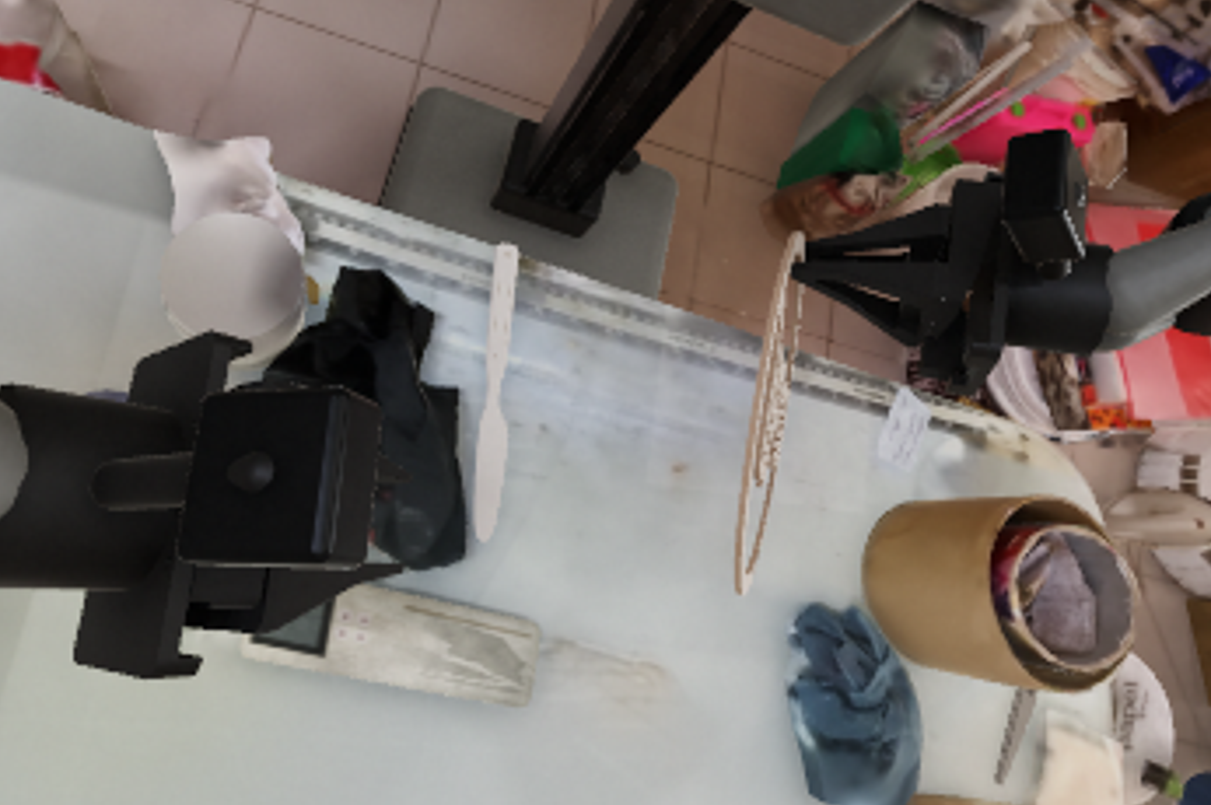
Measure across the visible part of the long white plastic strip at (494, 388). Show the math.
Real size ≈ 19.0 cm
Opposite edges: (486, 541), (503, 245)
Size in pixels = √((503 − 486)² + (541 − 245)²) = 296 px
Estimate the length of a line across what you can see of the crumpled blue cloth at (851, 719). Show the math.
Real size ≈ 8.6 cm
Opposite edges: (794, 731), (919, 706)
Size in pixels = √((919 − 794)² + (731 − 706)²) = 127 px
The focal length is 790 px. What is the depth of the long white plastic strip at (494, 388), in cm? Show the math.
Distance from the camera = focal length × real size / size in pixels = 790 × 19.0 / 296 = 50.7 cm
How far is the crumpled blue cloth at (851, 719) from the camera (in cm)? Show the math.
Distance from the camera = focal length × real size / size in pixels = 790 × 8.6 / 127 = 53.5 cm
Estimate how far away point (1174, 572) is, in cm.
167.4
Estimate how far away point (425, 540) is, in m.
0.454
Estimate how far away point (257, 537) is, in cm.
18.3
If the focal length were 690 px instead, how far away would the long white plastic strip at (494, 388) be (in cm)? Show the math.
Distance from the camera = focal length × real size / size in pixels = 690 × 19.0 / 296 = 44.3 cm
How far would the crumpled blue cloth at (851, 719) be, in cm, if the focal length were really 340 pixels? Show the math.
Distance from the camera = focal length × real size / size in pixels = 340 × 8.6 / 127 = 23.0 cm
